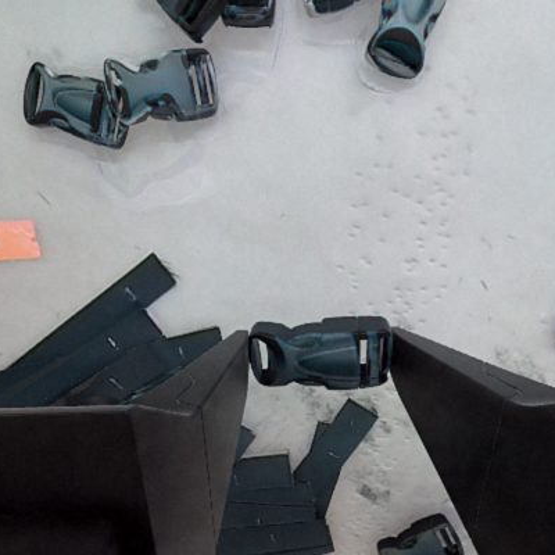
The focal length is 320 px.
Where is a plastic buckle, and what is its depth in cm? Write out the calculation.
Pixel: (168, 83)
Edge pixels: (107, 94), (216, 81)
Apparent size = sqrt((216 - 107)**2 + (94 - 81)**2) = 110 px
Real size ~ 4.7 cm
Distance from the camera = focal length * real size / apparent size = 320 * 4.7 / 110 = 13.7 cm
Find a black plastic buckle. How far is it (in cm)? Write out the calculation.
Pixel: (287, 361)
Edge pixels: (248, 357), (392, 351)
Apparent size = sqrt((392 - 248)**2 + (357 - 351)**2) = 144 px
Real size ~ 4.6 cm
Distance from the camera = focal length * real size / apparent size = 320 * 4.6 / 144 = 10.2 cm
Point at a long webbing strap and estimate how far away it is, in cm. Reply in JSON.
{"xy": [65, 351], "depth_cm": 17.5}
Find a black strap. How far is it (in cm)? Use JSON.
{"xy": [243, 539], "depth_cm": 19.0}
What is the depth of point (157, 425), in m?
0.042
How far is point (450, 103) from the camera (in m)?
0.154
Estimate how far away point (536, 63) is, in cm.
15.1
